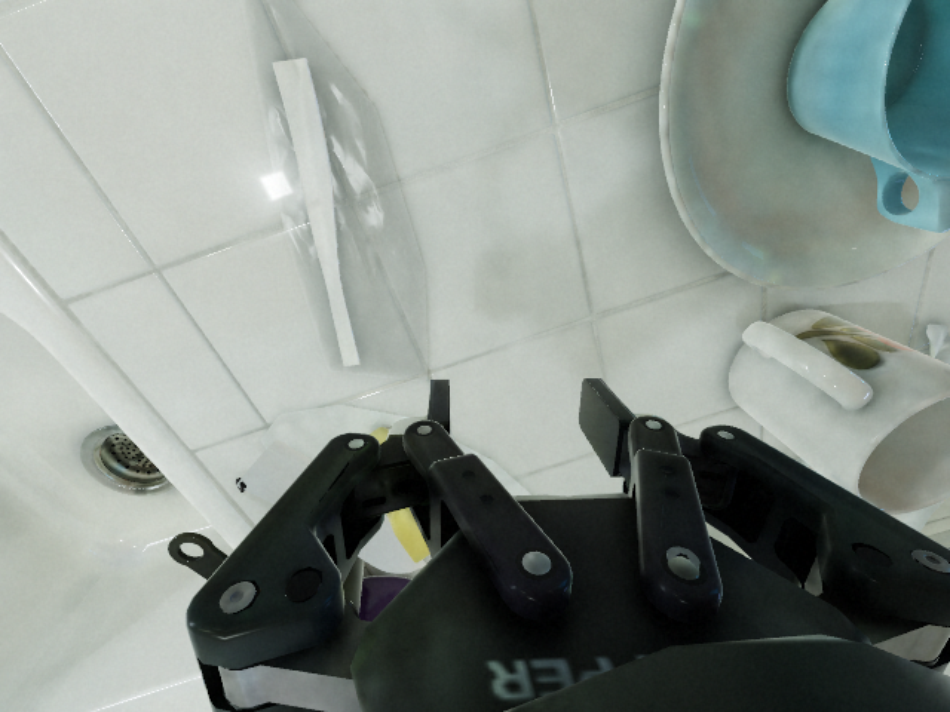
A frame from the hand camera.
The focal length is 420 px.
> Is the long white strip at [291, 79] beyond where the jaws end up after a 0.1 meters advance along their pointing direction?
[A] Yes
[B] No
[B]
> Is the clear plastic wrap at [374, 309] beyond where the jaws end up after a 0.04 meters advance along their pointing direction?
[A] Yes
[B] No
[A]
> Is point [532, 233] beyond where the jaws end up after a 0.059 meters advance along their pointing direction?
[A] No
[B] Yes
[B]
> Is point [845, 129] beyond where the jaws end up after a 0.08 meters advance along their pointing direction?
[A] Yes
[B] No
[B]
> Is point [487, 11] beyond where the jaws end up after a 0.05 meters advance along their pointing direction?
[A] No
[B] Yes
[B]
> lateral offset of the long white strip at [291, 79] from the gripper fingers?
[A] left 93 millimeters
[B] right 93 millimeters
[A]
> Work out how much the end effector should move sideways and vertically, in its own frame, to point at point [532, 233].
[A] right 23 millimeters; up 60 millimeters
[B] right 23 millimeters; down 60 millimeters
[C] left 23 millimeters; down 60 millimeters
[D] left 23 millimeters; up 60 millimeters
[A]
